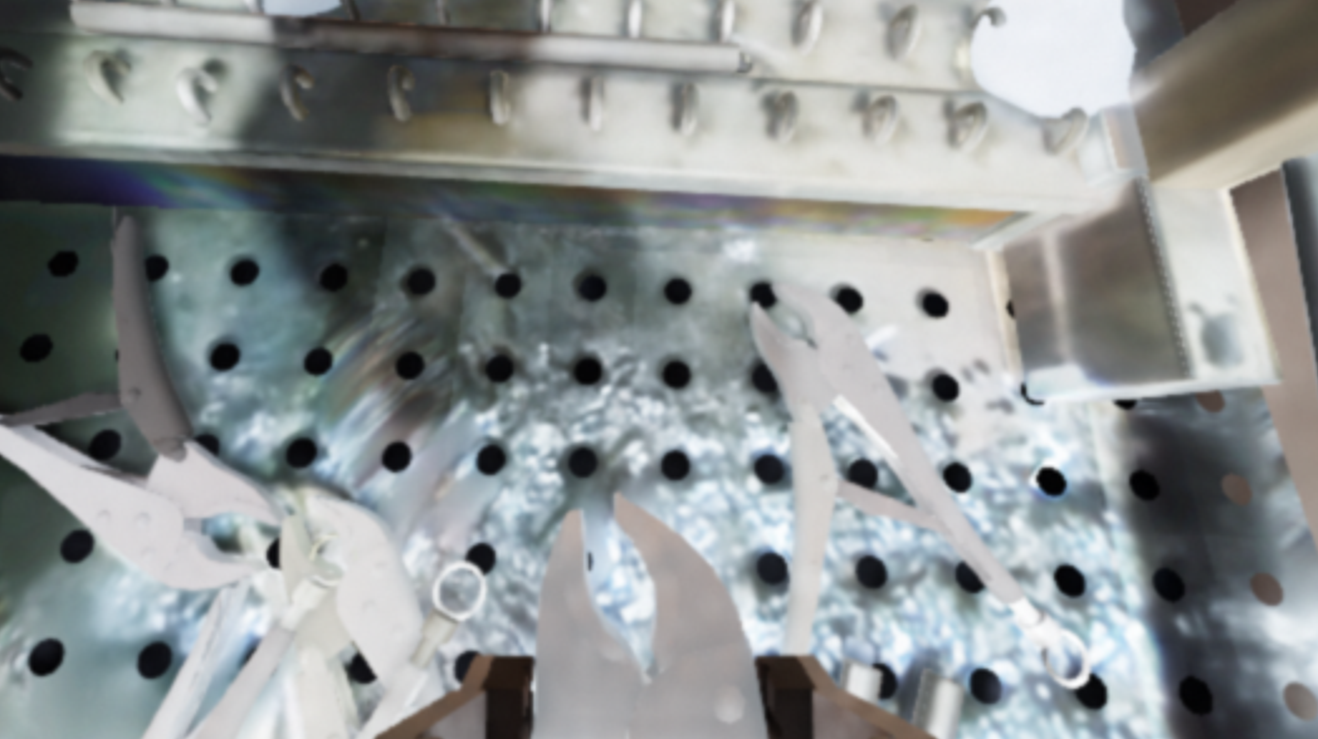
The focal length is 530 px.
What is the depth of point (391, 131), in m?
0.246
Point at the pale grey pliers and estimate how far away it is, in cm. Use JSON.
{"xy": [109, 509], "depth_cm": 26.1}
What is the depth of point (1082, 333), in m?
0.262
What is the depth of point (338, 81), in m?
0.251
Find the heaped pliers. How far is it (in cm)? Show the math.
Location: (386, 612)
Edges: (296, 628), (420, 609)
Size in pixels = √((420 - 296)² + (628 - 609)²) = 125 px
Real size ≈ 5.8 cm
Distance from the camera = focal length · real size / size in pixels = 530 · 5.8 / 125 = 24.6 cm
